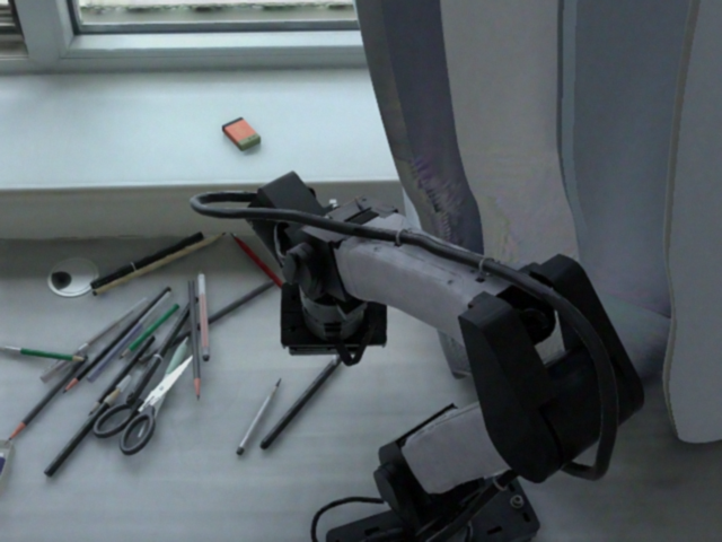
For this image, is the white cable grommet @ (84,272) less than 300 centimeters away from the camera? Write 1 for yes and 0 for no.
1
For this image, is pixel (447,331) less than 40 centimeters away from the camera? Write 1 for yes and 0 for no.
0
For this image, is the black pen @ (150,260) less than 200 centimeters away from the camera? Write 1 for yes and 0 for no.
1
For this image, is the black-handled scissors @ (167,383) less than 190 centimeters away from the camera? Write 1 for yes and 0 for no.
1
For this image, is pixel (715,414) less than 70 centimeters away from the camera? Write 1 for yes and 0 for no.
0
